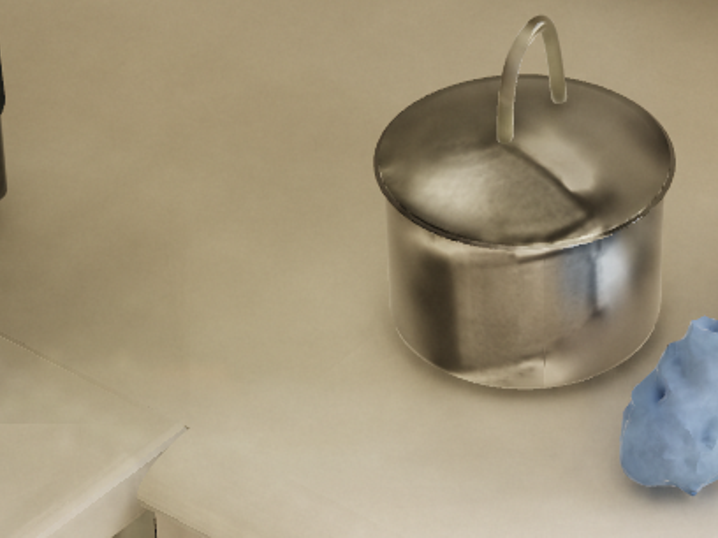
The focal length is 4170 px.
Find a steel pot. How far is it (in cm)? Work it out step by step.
Location: (578, 292)
Edges: (387, 245), (663, 249)
Size in pixels = √((663 − 387)² + (249 − 245)²) = 276 px
Real size ≈ 16.1 cm
Distance from the camera = focal length × real size / size in pixels = 4170 × 16.1 / 276 = 243.2 cm
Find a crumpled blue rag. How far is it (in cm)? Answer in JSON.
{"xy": [681, 412], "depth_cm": 233.4}
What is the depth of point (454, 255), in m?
2.386
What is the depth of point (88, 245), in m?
2.567
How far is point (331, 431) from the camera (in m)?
2.411
